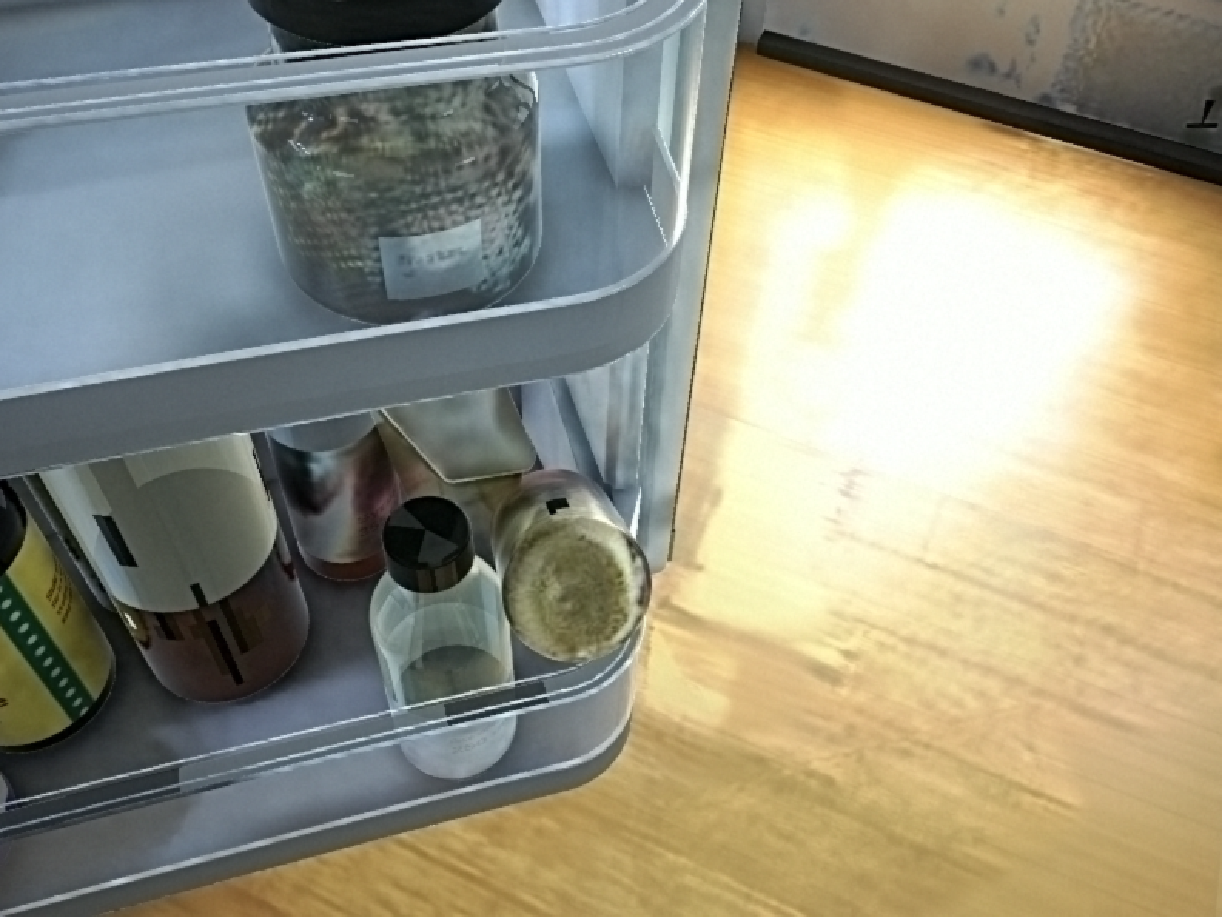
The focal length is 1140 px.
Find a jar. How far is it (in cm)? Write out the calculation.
Position in the image: (553, 490)
Opposite edges: (490, 535), (605, 492)
Span in the image = sqrt((605 - 490)**2 + (535 - 492)**2) = 123 px
Physical span ~ 5.1 cm
Distance = focal length * physical span / span in the image = 1140 * 5.1 / 123 = 47.3 cm
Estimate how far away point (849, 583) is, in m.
1.660
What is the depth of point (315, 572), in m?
0.559
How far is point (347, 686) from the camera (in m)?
0.521
